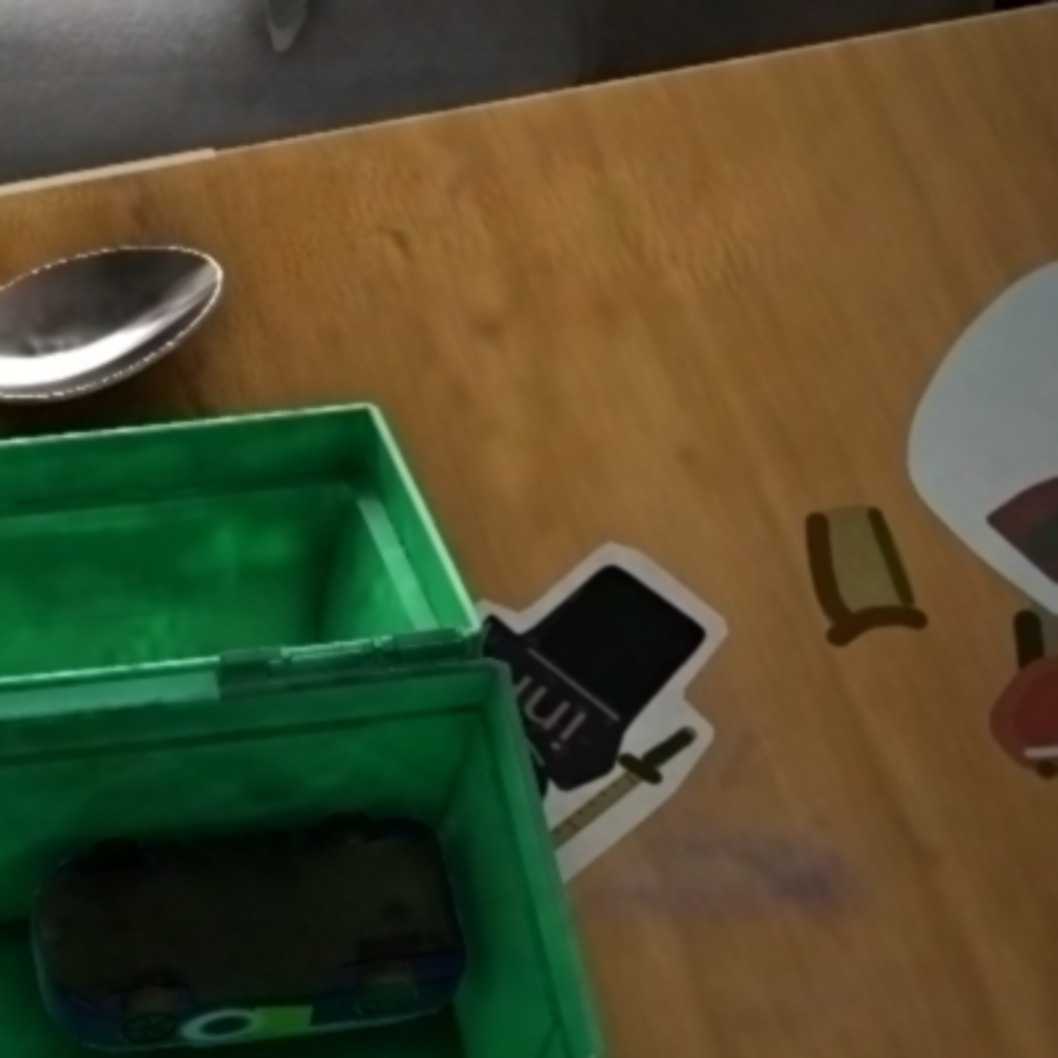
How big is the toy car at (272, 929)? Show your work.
Real size ≈ 6.9 cm
Edge pixels: (34, 956), (458, 908)
Size in the image = √((458 − 34)² + (956 − 908)²) = 427 px
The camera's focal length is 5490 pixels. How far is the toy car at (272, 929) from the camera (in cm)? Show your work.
Depth = focal length × real size / size in the image = 5490 × 6.9 / 427 = 88.7 cm
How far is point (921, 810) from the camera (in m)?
0.921
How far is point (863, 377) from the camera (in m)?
0.970
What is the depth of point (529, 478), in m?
0.953
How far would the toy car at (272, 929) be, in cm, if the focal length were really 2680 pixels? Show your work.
Depth = focal length × real size / size in the image = 2680 × 6.9 / 427 = 43.3 cm
